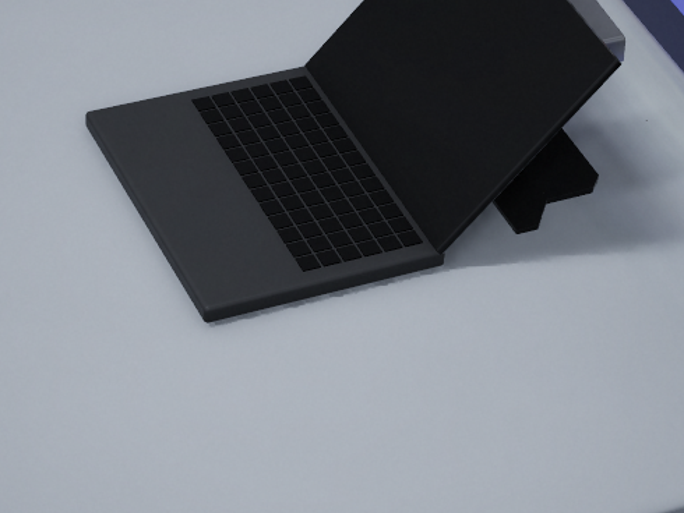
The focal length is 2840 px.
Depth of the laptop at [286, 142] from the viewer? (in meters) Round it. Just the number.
2.0
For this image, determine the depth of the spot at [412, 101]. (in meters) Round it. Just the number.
2.0
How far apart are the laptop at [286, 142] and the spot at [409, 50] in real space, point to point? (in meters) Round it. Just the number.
0.1
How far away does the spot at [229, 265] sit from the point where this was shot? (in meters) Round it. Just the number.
1.9
